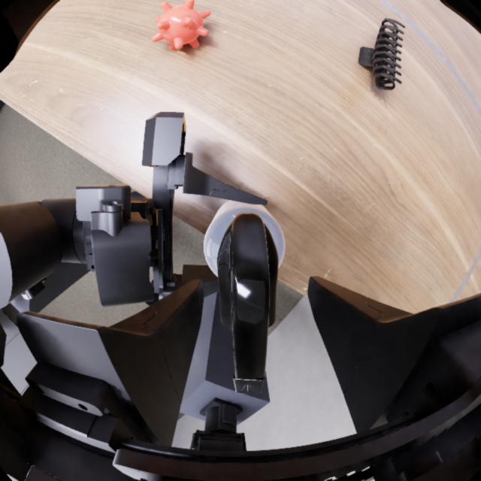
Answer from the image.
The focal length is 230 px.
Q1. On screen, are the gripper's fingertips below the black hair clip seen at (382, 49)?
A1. Yes.

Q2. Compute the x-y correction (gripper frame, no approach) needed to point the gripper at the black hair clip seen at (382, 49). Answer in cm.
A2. Right by 18.1cm, up by 23.9cm.

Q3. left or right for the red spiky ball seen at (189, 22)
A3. Left.

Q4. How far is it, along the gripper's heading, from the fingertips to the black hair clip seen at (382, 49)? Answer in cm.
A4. 15.0cm.

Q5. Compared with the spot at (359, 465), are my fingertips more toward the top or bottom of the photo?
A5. Top.

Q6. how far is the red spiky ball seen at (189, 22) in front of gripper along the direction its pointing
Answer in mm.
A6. 110mm.

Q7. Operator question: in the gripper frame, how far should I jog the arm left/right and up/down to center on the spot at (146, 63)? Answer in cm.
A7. Left by 11.9cm, up by 19.8cm.

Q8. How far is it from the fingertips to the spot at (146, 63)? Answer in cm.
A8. 28.3cm.

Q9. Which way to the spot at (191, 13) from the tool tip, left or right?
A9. Left.

